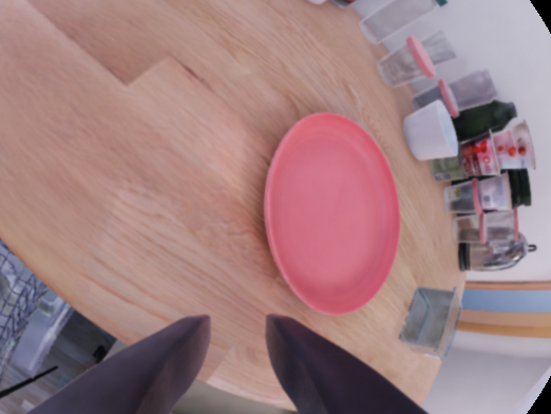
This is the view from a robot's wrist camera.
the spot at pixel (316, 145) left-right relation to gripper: Right.
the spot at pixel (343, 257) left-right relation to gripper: Right.
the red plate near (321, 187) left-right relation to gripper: Right.
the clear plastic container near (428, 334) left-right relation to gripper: Right.
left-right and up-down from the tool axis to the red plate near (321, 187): Right by 8.1 cm, up by 9.2 cm.
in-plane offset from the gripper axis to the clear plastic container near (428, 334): Right by 27.8 cm, down by 11.4 cm.
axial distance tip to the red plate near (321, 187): 11.6 cm.
